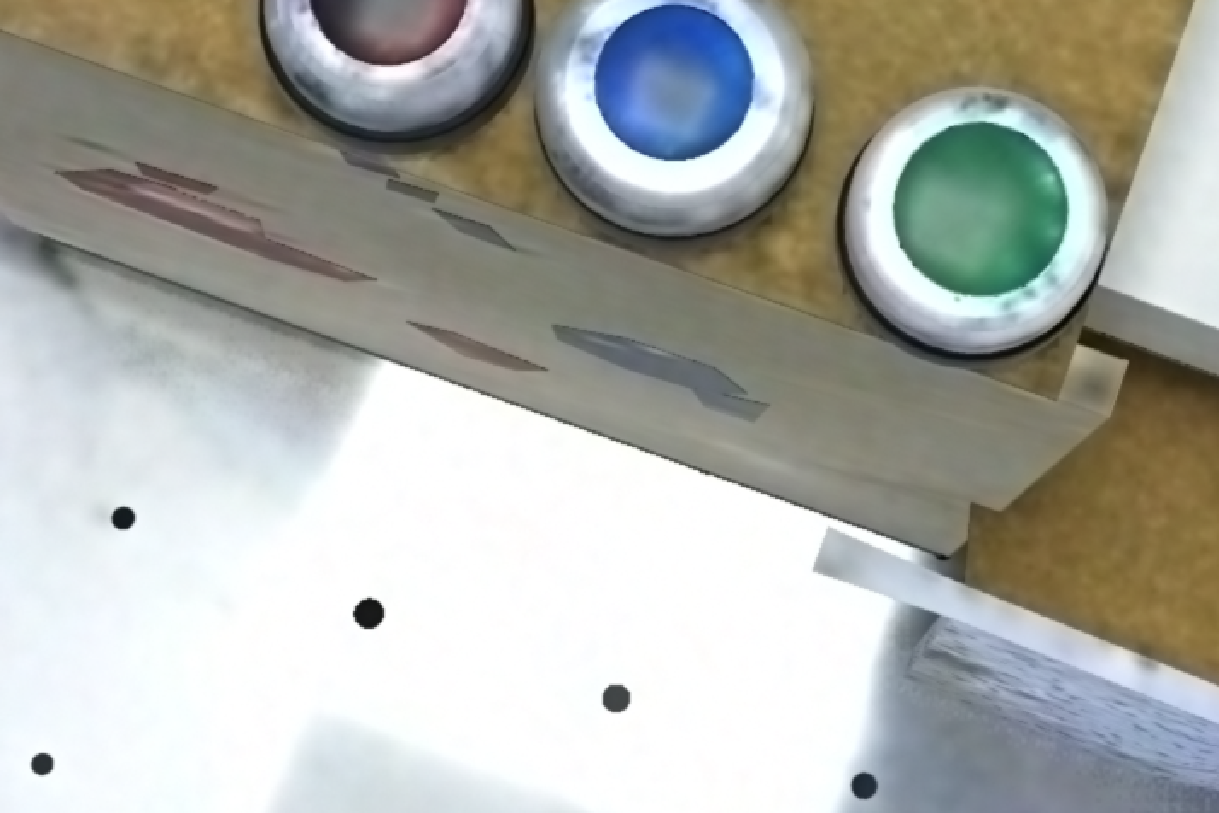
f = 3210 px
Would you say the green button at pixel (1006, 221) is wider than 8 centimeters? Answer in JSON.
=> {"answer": false}
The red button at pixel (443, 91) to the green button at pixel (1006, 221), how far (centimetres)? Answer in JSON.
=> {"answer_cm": 14.4}
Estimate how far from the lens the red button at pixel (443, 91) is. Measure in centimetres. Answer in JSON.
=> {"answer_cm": 80.2}
